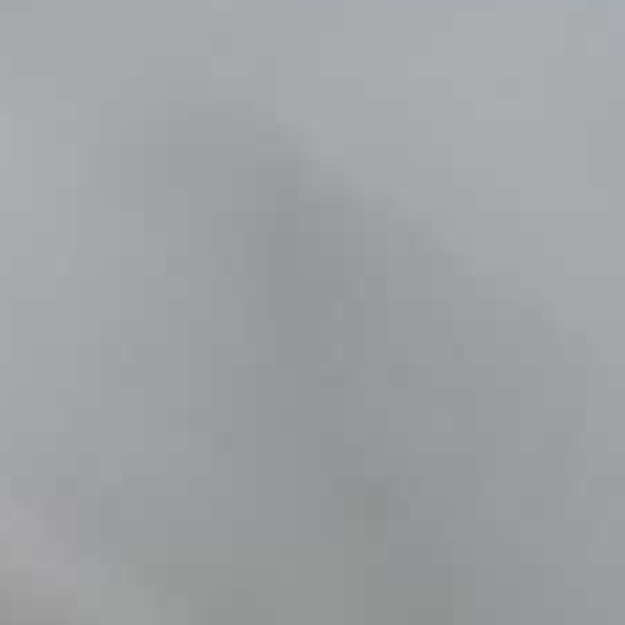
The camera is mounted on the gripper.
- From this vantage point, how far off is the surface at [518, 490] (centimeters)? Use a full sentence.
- Measured from the camera, the surface at [518, 490] is 20.0 centimeters away.
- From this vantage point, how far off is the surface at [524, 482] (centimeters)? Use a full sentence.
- Measured from the camera, the surface at [524, 482] is 20.1 centimeters away.
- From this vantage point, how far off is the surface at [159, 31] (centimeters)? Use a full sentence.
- Measured from the camera, the surface at [159, 31] is 22.9 centimeters away.
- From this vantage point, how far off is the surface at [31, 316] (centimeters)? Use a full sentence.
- Measured from the camera, the surface at [31, 316] is 21.0 centimeters away.
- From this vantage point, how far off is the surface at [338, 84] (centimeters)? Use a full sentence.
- Measured from the camera, the surface at [338, 84] is 22.5 centimeters away.
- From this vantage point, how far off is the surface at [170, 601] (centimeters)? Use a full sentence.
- Measured from the camera, the surface at [170, 601] is 19.4 centimeters away.
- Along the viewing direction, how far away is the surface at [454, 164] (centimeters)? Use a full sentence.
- Seen from the camera, the surface at [454, 164] lies at a depth of 22.0 centimeters.
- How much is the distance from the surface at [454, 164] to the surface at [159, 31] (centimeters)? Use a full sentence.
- A string stretched from the surface at [454, 164] to the surface at [159, 31] would measure 4.7 centimeters.
